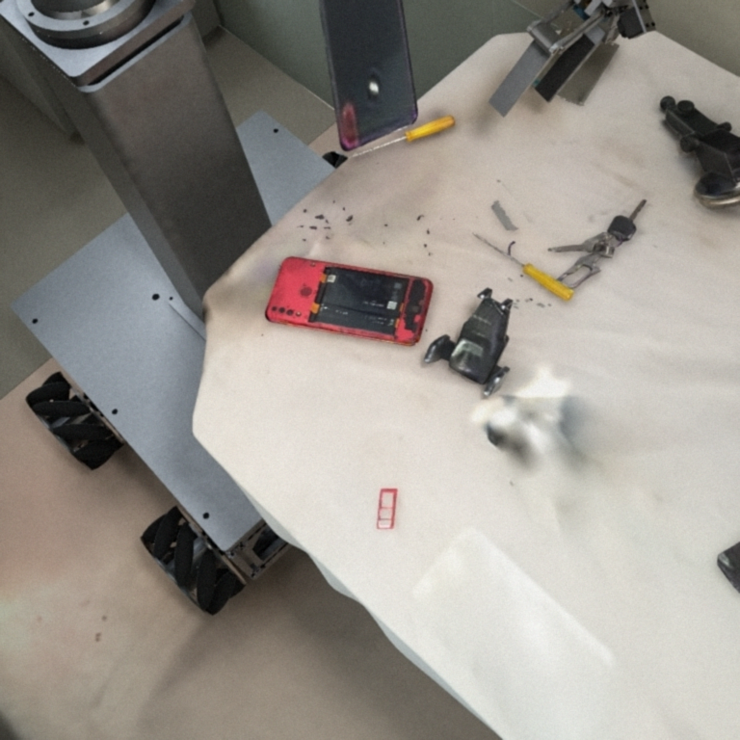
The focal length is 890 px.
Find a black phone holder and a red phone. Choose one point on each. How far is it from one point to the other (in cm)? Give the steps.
Black phone holder: pixel (472, 354), depth ≈ 85.4 cm
Red phone: pixel (356, 292), depth ≈ 92.3 cm
Offset in the image plane ≈ 13.1 cm
Depth offset = 92.3 - 85.4 = 6.9 cm
Total distance = √(offset in the image plane² + depth offset²) = √(13.1² + 6.9²) = 14.8 cm
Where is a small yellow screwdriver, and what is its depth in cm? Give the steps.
Location: (423, 130)
Edge pixels: (352, 157), (454, 119)
Apparent span = √((454 - 352)² + (157 - 119)²) = 109 px
Real span ≈ 12.3 cm
Distance = focal length · real span / apparent span = 890 · 12.3 / 109 = 100.4 cm
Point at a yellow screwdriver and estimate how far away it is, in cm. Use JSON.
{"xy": [568, 294], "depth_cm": 88.8}
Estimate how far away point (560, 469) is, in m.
0.823
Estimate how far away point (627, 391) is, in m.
0.849
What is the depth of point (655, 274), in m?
0.900
